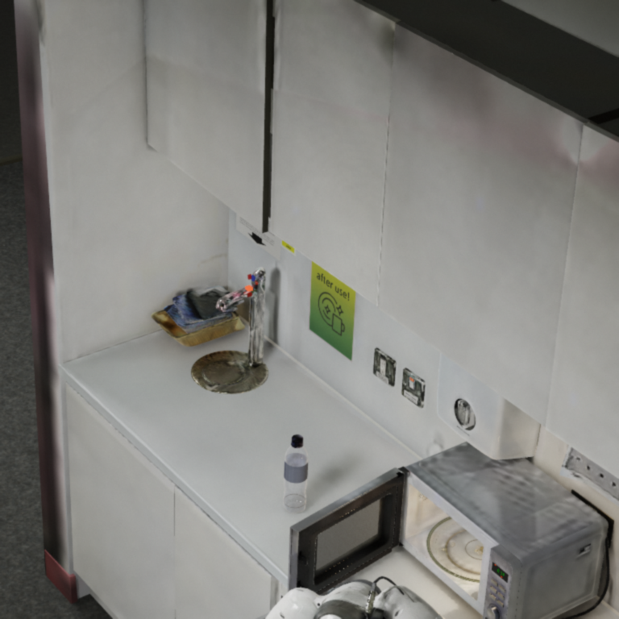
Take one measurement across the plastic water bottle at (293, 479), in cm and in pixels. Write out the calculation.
Real size ≈ 5.9 cm
Opposite edges: (283, 479), (307, 480)
Size in pixels = √((307 - 283)² + (480 - 479)²) = 24 px
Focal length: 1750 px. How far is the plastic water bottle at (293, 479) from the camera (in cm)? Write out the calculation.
Depth = focal length · real size / size in pixels = 1750 · 5.9 / 24 = 430.2 cm
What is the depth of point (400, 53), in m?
3.798
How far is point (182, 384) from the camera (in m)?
4.991
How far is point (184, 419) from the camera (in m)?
4.842
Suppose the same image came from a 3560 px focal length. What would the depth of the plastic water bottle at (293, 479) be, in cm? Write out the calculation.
Depth = focal length · real size / size in pixels = 3560 · 5.9 / 24 = 875.2 cm
